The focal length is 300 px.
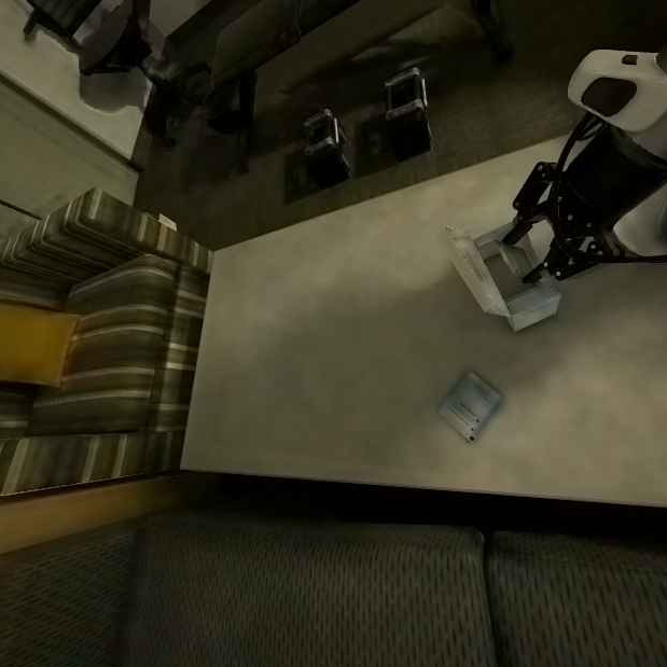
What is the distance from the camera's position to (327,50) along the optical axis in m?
1.61

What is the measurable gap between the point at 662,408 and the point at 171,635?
35.27 inches

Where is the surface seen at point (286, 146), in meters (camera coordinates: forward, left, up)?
(1.581, 0.243, 1.026)

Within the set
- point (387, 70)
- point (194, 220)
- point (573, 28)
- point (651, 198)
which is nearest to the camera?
point (651, 198)

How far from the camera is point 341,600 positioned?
499 mm

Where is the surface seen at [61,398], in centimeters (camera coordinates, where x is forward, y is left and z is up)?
(107.6, 85.2, -19.2)

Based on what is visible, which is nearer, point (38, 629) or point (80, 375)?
point (38, 629)

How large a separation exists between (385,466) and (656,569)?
348 mm

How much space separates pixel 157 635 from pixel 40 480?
17.12 inches

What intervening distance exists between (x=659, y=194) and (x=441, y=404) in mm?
434

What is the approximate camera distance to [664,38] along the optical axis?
30.41 inches

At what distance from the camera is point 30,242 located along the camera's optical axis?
1112 mm

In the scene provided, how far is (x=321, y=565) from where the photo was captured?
532mm

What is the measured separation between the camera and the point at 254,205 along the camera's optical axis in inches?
62.57

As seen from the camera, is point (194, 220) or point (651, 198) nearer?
point (651, 198)

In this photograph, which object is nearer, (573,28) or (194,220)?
(573,28)

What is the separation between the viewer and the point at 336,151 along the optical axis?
3.915 ft

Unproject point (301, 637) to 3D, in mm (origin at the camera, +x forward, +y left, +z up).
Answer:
(518, 43, -465)

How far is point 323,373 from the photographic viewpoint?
59.6cm

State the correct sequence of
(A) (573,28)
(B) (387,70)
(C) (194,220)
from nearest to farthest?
(A) (573,28) → (B) (387,70) → (C) (194,220)

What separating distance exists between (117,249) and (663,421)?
144.1 centimetres

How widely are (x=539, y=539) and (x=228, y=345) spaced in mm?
696

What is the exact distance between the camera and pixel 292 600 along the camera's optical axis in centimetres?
54.0
